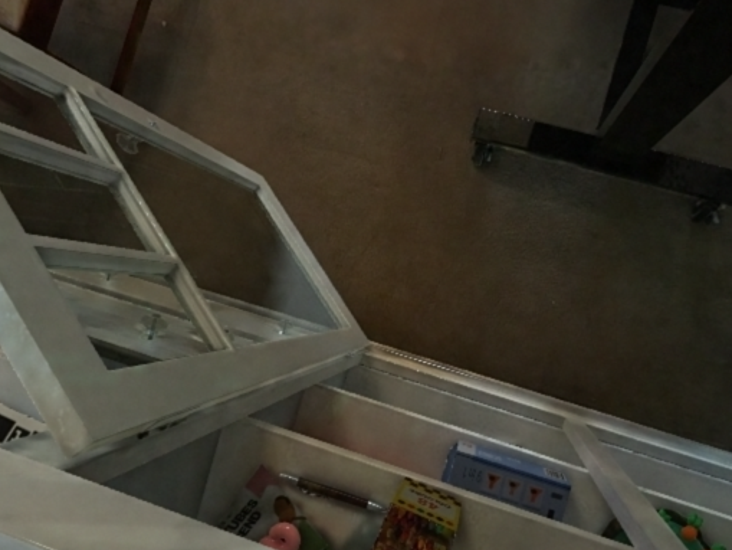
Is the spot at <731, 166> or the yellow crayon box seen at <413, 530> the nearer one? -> That's the yellow crayon box seen at <413, 530>.
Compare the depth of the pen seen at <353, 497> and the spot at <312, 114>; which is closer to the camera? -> The pen seen at <353, 497> sits closer.
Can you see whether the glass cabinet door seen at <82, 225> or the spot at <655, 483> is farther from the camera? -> The farther one is the spot at <655, 483>.
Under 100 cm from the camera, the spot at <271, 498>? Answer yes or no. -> Yes
